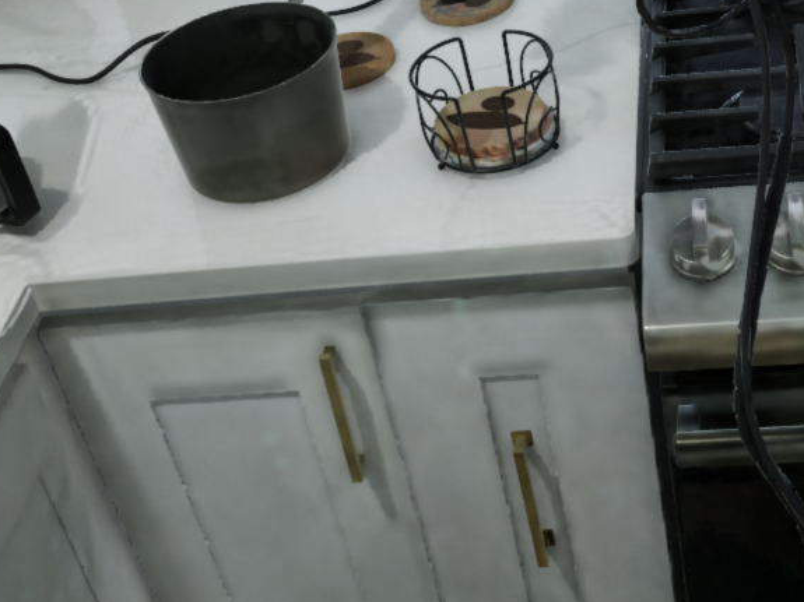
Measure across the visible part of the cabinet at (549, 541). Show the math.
Real size ≈ 23.3 cm
Edges: (429, 557), (666, 526)
Apparent size = √((666 - 429)² + (557 - 526)²) = 239 px
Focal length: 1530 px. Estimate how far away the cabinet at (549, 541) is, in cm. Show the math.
Distance from the camera = focal length × real size / apparent size = 1530 × 23.3 / 239 = 149.2 cm
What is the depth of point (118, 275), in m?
1.258
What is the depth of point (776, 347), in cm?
114.4
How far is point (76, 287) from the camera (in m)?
1.266
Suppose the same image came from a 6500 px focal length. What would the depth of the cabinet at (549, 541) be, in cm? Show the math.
Distance from the camera = focal length × real size / apparent size = 6500 × 23.3 / 239 = 633.7 cm
